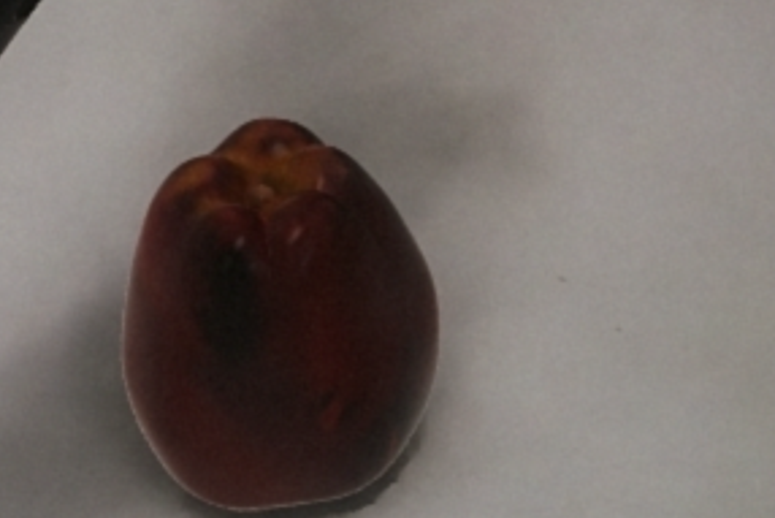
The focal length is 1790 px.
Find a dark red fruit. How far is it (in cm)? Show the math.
Location: (223, 321)
Edge pixels: (281, 120), (281, 506)
Span in pixels = 506 − 120 = 386 px
Actual span ≈ 8.7 cm
Distance from the camera = focal length × actual span ÷ span in pixels = 1790 × 8.7 ÷ 386 = 40.3 cm
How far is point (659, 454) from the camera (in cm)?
42.3
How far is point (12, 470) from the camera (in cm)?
44.6
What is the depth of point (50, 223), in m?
0.497
